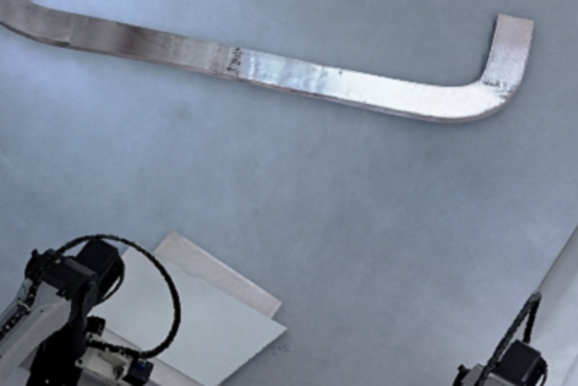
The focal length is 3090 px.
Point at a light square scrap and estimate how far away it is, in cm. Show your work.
Pixel: (197, 265)
Endpoints: (163, 241), (279, 307)
Size in pixels = √((279 − 163)² + (307 − 241)²) = 133 px
True size ≈ 19.2 cm
Depth = focal length × true size ÷ size in pixels = 3090 × 19.2 ÷ 133 = 446.1 cm
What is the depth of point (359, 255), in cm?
433.4
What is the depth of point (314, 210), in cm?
437.0
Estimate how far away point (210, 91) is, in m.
4.47
